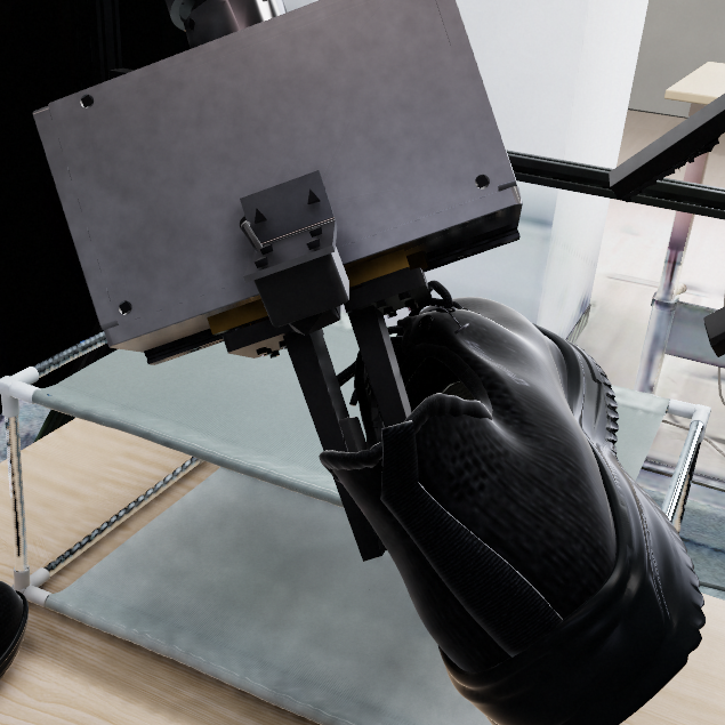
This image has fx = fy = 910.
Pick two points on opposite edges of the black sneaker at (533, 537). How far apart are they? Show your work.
True size ≈ 16.1 cm
Opposite edges: (404, 318), (636, 710)
Size in the image = sqrt((636 - 404)^2 + (710 - 318)^2) = 456 px
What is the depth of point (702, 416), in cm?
70.6
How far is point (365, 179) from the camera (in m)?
0.287
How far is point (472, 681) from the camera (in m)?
0.275
